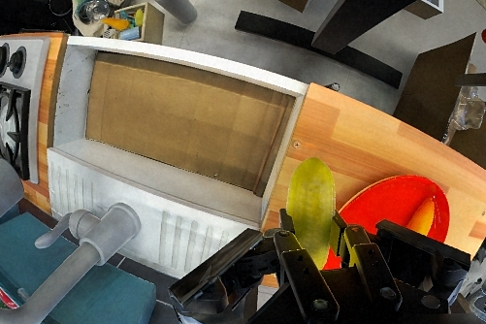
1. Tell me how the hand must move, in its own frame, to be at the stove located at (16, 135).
378 millimetres left, 82 millimetres up, 24 millimetres forward
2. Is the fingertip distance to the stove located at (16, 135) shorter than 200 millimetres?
no
